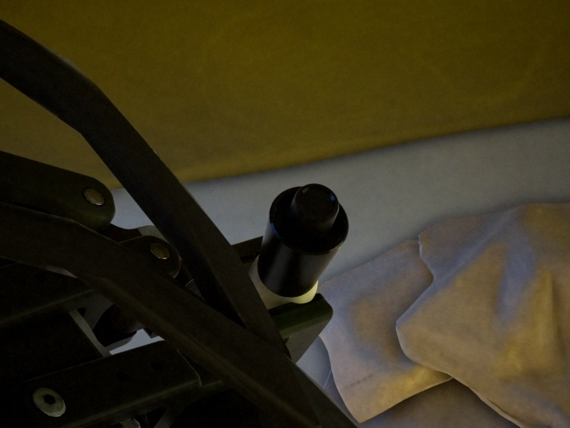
Question: Given the spot at pixel 109,312 and the spot at pixel 533,271, return the one farther from the camera.
Answer: The spot at pixel 533,271

Question: What's the as-the-crow-flies distance from the spot at pixel 533,271 to the spot at pixel 568,386 in cm?
Answer: 4.8 cm

Question: How far is the spot at pixel 521,374 from where the picture was taken in cm?
Answer: 45.4 cm

Question: How far is the spot at pixel 165,419 from where the picture was taken in cm?
Answer: 22.6 cm

Question: the camera and the spot at pixel 550,326 more than 21 cm apart?
Answer: Yes

Question: What's the distance to the spot at pixel 568,386 from the camera position in cm?
Answer: 45.6 cm

Question: More than 11 cm between the camera and the spot at pixel 68,407?
Answer: Yes

